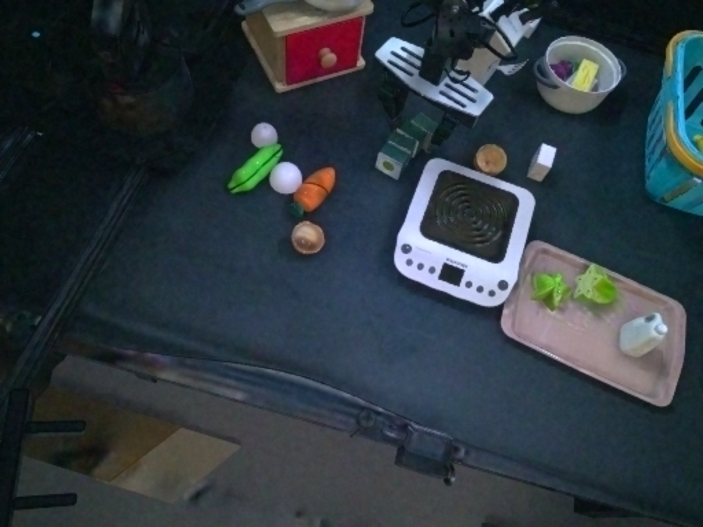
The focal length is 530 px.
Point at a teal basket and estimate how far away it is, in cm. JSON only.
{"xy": [681, 58], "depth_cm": 70.9}
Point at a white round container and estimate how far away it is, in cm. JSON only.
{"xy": [570, 96], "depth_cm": 78.6}
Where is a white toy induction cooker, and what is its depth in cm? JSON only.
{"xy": [488, 238], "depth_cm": 66.8}
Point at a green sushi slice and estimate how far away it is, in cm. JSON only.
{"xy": [418, 133], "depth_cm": 72.8}
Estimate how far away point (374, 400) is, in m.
0.59
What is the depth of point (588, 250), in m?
0.72
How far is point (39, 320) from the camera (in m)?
0.58
